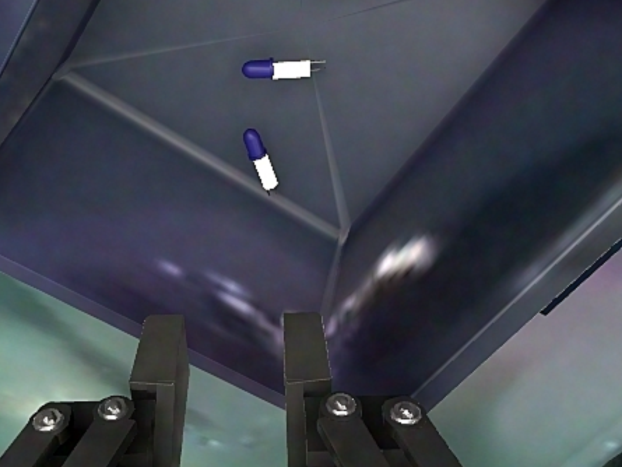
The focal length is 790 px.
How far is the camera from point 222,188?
23.2 centimetres

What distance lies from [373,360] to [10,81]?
4.40 inches

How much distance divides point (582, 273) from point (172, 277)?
0.104 meters

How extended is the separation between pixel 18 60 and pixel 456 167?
116 millimetres

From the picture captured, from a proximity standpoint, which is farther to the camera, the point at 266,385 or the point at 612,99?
the point at 266,385

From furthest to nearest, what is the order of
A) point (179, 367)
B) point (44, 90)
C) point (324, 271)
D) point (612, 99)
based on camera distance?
1. point (324, 271)
2. point (44, 90)
3. point (612, 99)
4. point (179, 367)

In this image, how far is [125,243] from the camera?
20.9 centimetres

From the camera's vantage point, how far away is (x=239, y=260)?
22.8cm

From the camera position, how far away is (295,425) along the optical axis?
0.429 ft

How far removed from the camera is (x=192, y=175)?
228mm

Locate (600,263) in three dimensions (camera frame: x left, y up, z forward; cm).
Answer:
(-6.2, -0.7, 17.3)

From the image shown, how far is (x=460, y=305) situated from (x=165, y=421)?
0.083 m

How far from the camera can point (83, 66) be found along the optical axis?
0.214 m

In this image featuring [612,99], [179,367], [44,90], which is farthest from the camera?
[44,90]

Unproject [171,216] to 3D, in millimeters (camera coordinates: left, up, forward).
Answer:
(39, 5, 221)

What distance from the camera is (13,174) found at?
0.655ft

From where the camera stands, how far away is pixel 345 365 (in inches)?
8.55

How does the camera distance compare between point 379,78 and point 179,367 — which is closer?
point 179,367

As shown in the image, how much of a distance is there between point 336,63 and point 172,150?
0.172 feet

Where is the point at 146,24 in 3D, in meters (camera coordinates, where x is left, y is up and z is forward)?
(0.044, 0.055, 0.209)

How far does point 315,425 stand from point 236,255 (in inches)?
4.19

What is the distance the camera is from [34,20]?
13.9 centimetres
